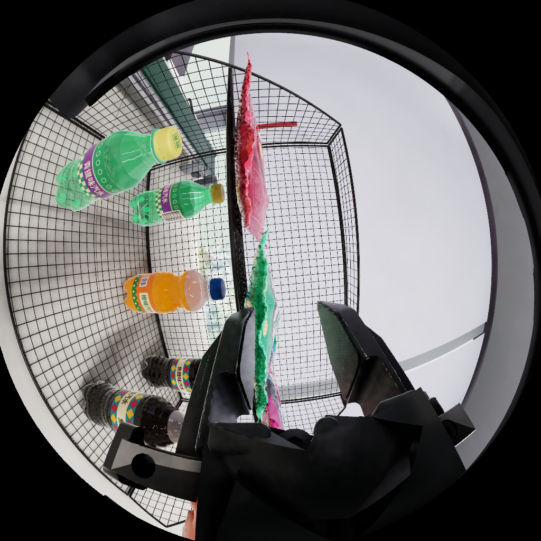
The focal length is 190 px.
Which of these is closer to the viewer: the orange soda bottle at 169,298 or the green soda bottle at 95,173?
green soda bottle
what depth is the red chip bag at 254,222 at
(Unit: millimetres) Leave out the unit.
160
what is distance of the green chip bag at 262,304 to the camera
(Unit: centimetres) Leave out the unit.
13
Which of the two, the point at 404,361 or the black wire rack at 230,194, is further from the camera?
point at 404,361
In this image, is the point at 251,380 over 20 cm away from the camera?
No
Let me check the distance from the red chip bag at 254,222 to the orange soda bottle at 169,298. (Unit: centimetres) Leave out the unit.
15
